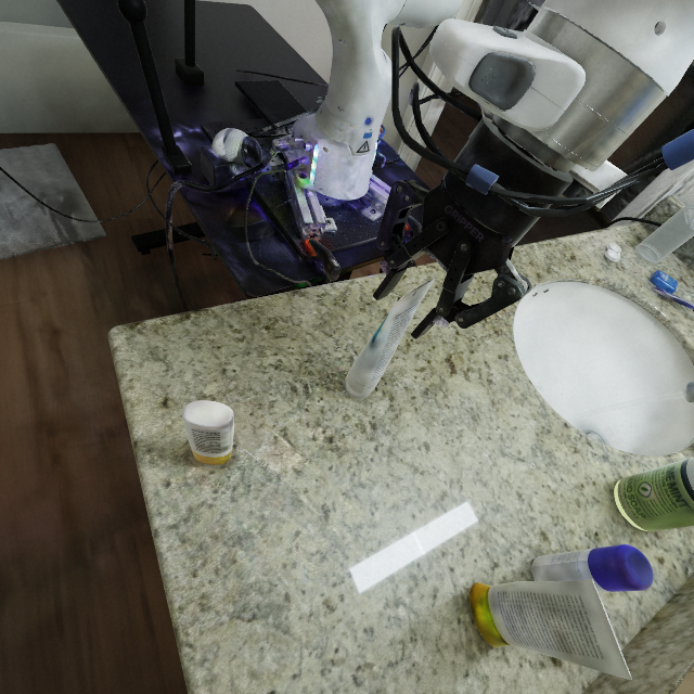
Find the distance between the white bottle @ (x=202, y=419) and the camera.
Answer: 30.8 cm
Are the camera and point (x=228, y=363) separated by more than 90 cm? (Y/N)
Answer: N
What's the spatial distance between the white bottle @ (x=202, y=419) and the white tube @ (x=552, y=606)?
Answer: 31.9 cm
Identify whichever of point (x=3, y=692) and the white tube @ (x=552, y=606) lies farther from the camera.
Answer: Point (x=3, y=692)
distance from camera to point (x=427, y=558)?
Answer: 40.6 cm
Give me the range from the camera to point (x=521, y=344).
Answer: 77.7 cm
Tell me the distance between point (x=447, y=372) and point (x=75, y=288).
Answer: 144.1 cm
